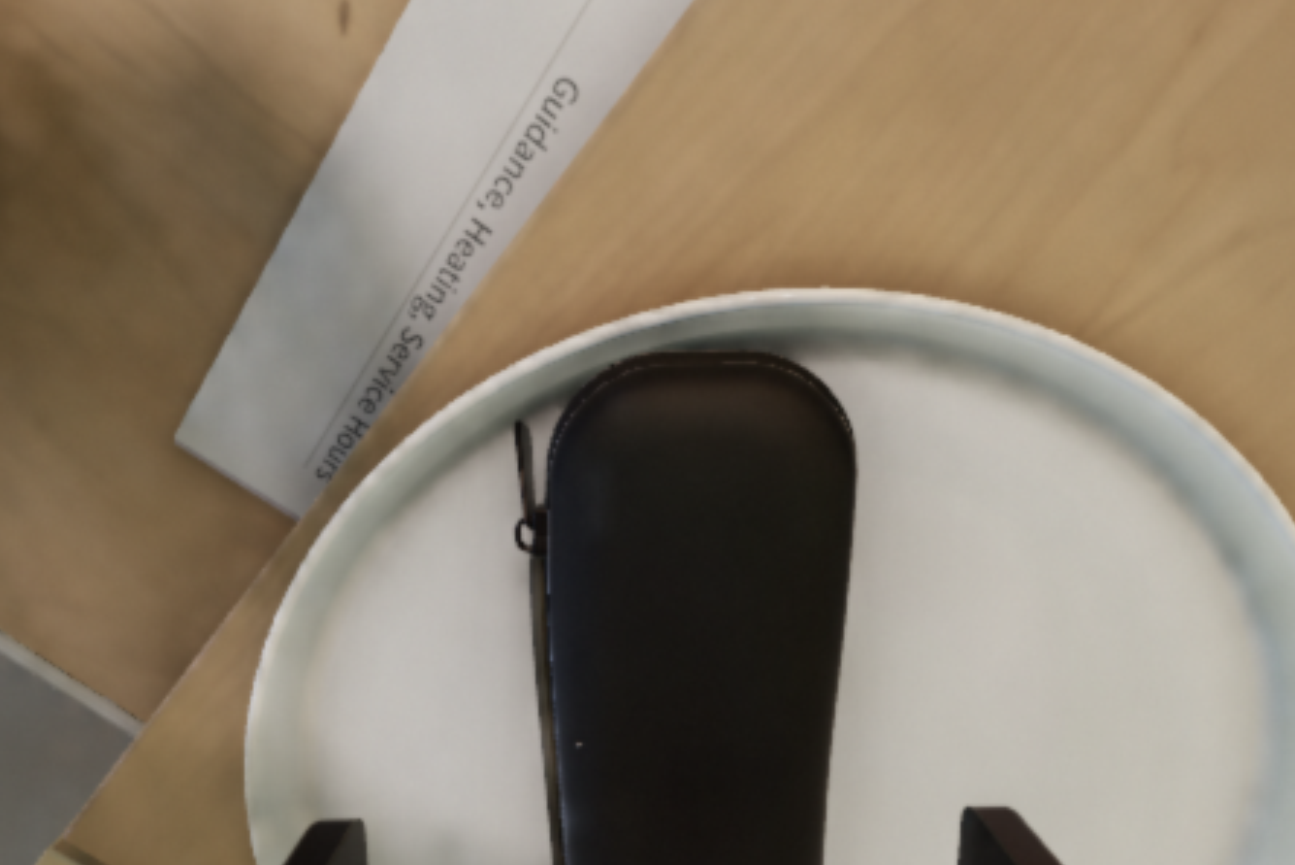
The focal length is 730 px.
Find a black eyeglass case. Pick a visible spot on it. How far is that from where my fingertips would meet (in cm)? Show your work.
Where the fingertips would meet: at (664, 816), depth ≈ 12.0 cm
Black eyeglass case: at (676, 502), depth ≈ 12.9 cm
Forward = object depth − fingertip depth = 12.9 − 12.0 = 0.9 cm
Right of the fingertips ≈ 0.2 cm
Down from the fingertips ≈ -5.1 cm
Distance = √(forward² + right² + down²) = √(0.9² + 0.2² + (-5.1)²) = 5.2 cm
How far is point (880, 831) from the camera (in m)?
0.194
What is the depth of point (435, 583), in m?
0.174
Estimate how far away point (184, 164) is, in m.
0.187
